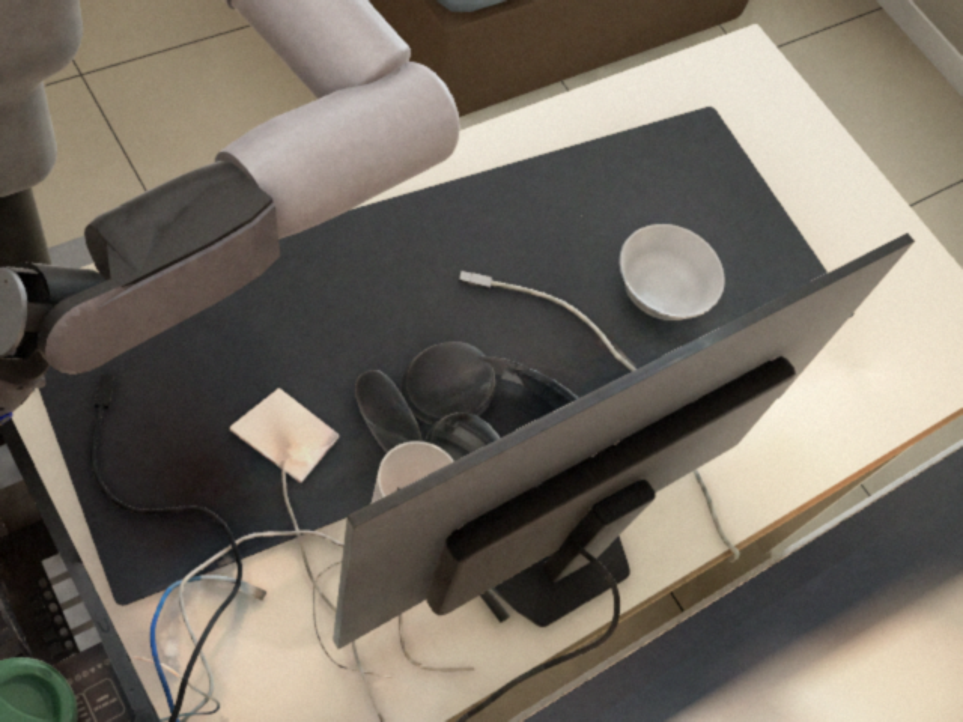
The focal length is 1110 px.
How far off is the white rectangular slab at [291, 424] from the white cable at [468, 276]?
0.273 meters
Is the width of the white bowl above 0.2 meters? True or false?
false
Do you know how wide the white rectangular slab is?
0.088 meters
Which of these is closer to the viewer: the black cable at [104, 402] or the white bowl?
the black cable
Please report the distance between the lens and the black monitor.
0.943 meters
